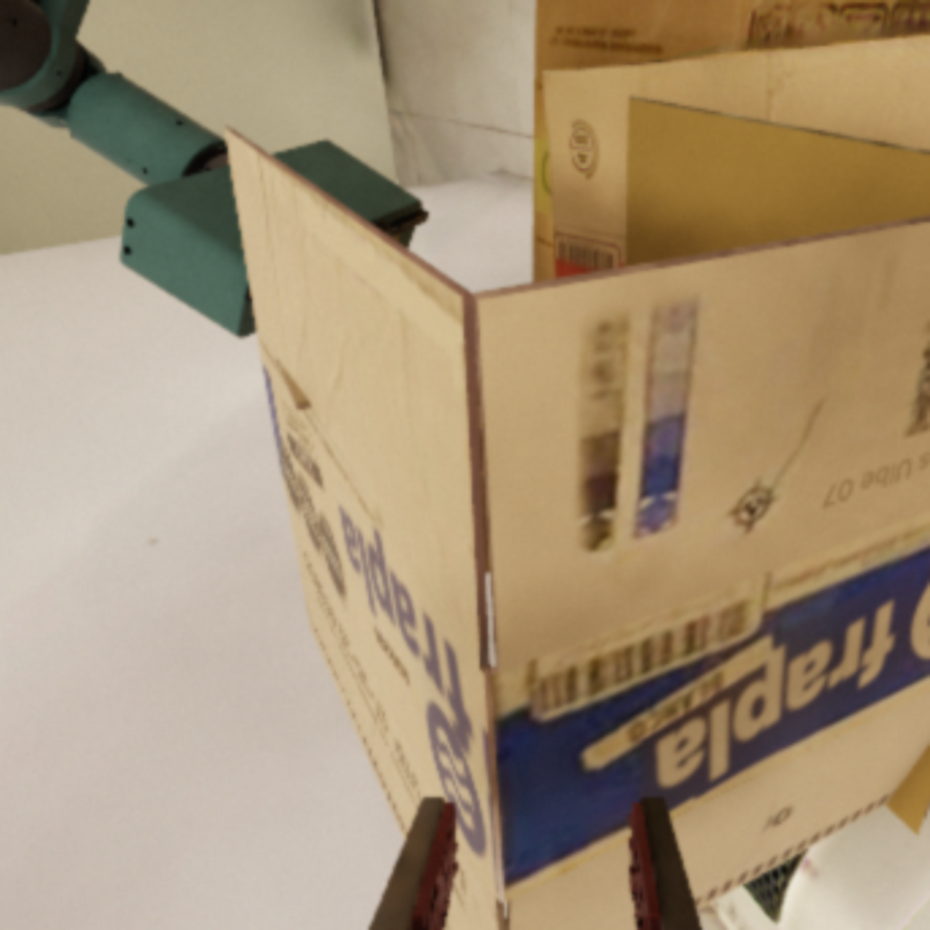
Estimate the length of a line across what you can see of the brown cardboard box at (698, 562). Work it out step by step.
Real size ≈ 32.3 cm
Opposite edges: (665, 103), (723, 896)
Size in the image = √((723 - 665)² + (896 - 103)²) = 795 px
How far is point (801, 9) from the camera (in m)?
0.35
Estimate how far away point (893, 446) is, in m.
0.22
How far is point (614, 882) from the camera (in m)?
0.24
